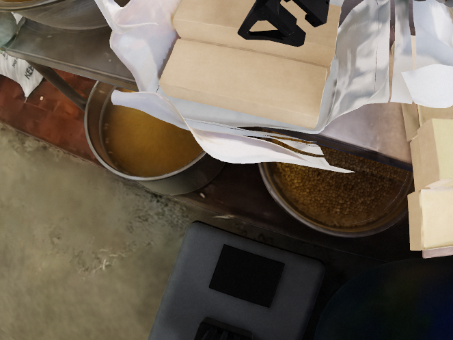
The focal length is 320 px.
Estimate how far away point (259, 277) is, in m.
0.910
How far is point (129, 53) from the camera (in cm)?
36.9
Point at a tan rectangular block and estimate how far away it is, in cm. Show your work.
Pixel: (294, 83)
Edges: (166, 63), (321, 99)
Span in pixels = sqrt((321 - 166)**2 + (99 - 63)**2) = 159 px
Physical span ~ 21.8 cm
Distance = focal length * physical span / span in pixels = 320 * 21.8 / 159 = 43.9 cm
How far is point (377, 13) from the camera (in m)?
0.372
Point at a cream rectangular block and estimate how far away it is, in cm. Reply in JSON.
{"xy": [430, 219], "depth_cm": 33.8}
